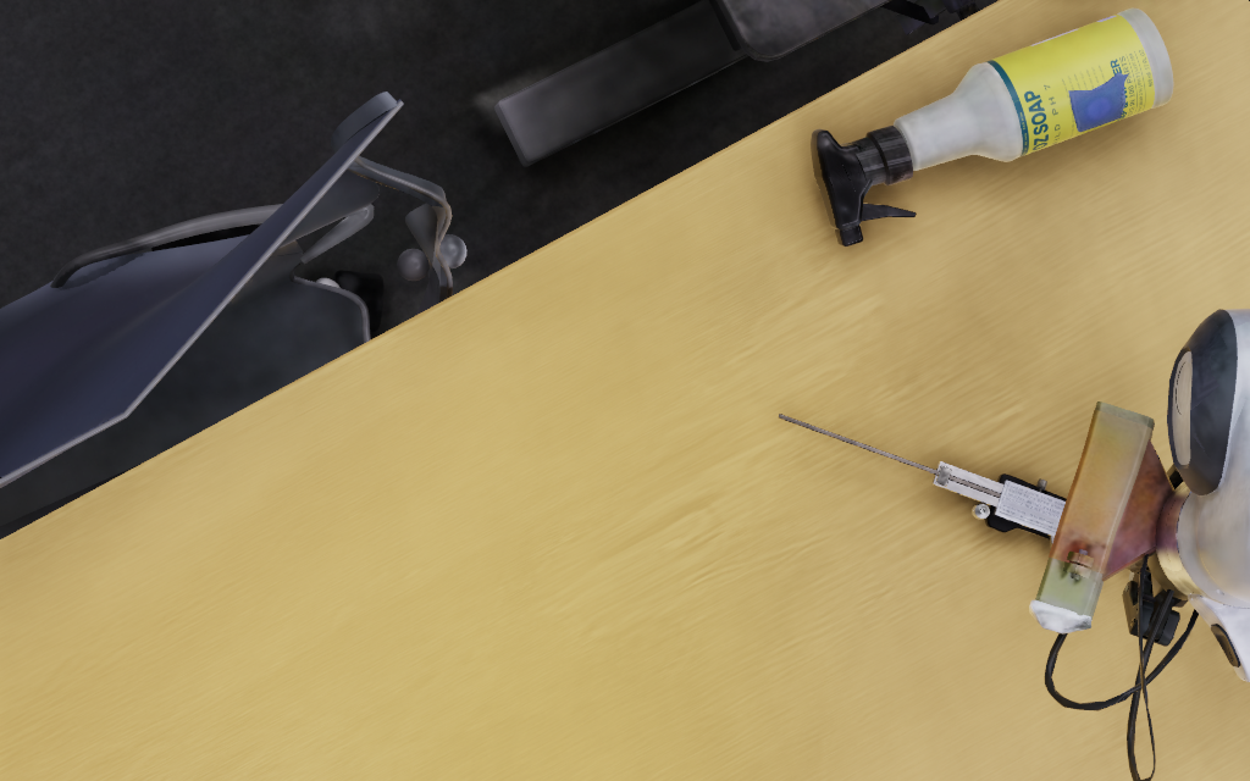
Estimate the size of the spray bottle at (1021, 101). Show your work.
True size: about 18.6 cm
Endpoints: (907, 144), (1166, 49)
Size in the image = sqrt((1166 - 907)^2 + (144 - 49)^2) = 276 px
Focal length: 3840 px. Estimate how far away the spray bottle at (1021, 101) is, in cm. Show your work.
Depth = focal length * true size / size in the image = 3840 * 18.6 / 276 = 258.8 cm
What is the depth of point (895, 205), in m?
2.59
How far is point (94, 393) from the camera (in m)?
2.35
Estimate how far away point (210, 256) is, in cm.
254.0
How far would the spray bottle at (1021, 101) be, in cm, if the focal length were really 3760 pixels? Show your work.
Depth = focal length * true size / size in the image = 3760 * 18.6 / 276 = 253.4 cm
